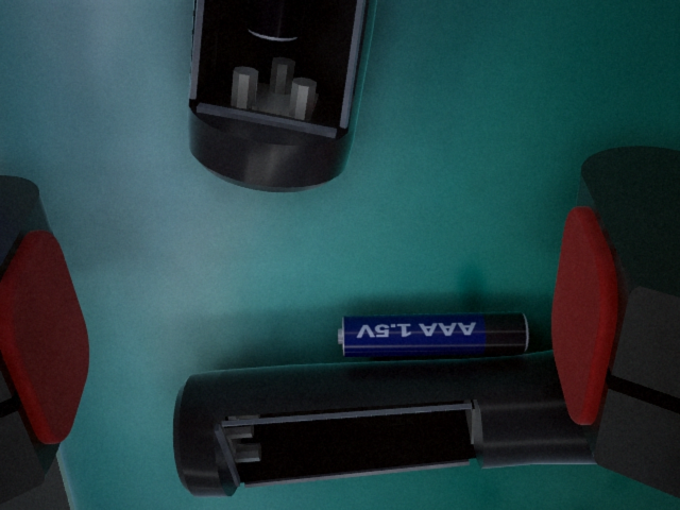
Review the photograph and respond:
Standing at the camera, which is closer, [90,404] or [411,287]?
[411,287]

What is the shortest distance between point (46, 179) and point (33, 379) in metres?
0.054

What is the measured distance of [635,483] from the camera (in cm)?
20.6

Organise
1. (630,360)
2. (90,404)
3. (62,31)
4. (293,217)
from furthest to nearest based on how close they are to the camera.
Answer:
(90,404) → (293,217) → (62,31) → (630,360)

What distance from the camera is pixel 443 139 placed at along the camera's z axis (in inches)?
5.75

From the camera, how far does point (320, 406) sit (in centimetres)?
15.8

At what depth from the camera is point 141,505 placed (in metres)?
0.211

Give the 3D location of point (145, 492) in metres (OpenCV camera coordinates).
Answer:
(-0.058, 0.071, 0.208)

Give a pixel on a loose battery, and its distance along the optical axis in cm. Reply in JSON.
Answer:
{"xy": [485, 326], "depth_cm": 16.3}

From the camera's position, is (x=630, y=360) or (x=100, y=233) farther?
(x=100, y=233)

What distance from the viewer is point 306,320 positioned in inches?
6.79

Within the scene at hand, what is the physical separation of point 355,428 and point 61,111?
0.343 ft

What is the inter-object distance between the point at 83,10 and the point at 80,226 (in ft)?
0.159

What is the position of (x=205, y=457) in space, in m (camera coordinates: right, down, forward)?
(-0.030, 0.045, 0.157)

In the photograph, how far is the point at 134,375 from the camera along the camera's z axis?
182 mm

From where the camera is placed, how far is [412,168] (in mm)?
150

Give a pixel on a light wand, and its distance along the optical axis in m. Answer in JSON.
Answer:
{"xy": [492, 421], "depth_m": 0.156}

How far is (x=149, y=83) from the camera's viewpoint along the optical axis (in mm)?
139
